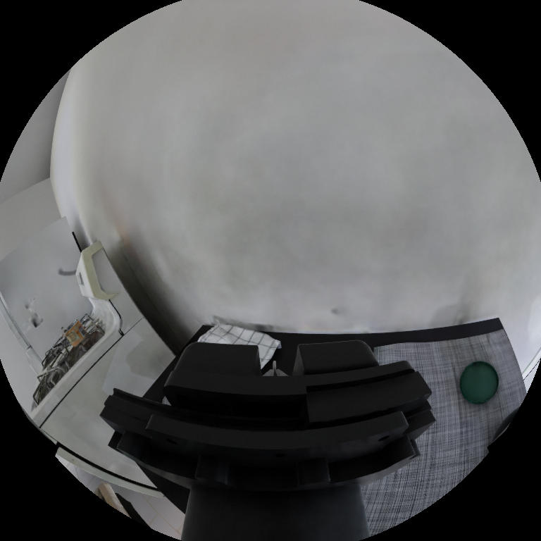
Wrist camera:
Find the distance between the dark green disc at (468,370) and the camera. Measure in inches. 7.4 inches, roughly.
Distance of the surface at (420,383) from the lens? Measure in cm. The camera is 3.0 centimetres from the surface at (420,383).
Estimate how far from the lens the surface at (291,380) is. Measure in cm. Estimated at 3.6 centimetres.
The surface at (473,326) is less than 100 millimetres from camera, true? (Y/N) N
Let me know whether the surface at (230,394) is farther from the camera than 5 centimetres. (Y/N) N
